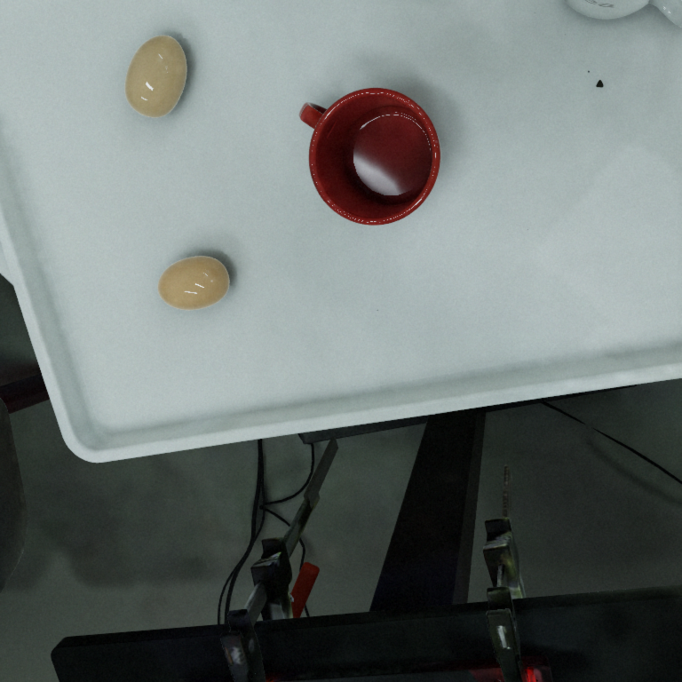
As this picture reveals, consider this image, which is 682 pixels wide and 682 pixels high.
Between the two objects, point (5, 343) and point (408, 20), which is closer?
point (408, 20)

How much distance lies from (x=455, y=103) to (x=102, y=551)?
143.0cm

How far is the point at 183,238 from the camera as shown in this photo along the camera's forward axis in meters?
0.64

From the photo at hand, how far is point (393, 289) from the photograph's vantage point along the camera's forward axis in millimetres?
614

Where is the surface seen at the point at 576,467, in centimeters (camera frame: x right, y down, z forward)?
(44.0, 23.6, 137.8)

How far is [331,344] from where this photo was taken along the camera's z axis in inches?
25.13

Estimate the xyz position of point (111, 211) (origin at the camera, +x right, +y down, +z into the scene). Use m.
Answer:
(-0.203, -0.114, 0.652)

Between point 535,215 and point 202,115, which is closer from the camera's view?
point 535,215

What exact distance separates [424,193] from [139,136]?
26.9 cm

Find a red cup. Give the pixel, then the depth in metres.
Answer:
(353,151), 0.589 metres

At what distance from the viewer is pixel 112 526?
64.79 inches

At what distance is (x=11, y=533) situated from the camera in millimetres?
84

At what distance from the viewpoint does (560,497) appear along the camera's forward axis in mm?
1399

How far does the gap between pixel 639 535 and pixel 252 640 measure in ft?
3.43

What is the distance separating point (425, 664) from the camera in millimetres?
564

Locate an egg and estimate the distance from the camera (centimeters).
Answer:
(198, 288), 60.5 centimeters

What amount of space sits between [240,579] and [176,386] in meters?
1.04

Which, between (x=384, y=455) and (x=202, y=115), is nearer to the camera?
(x=202, y=115)

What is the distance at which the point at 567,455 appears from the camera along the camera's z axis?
1.38 meters
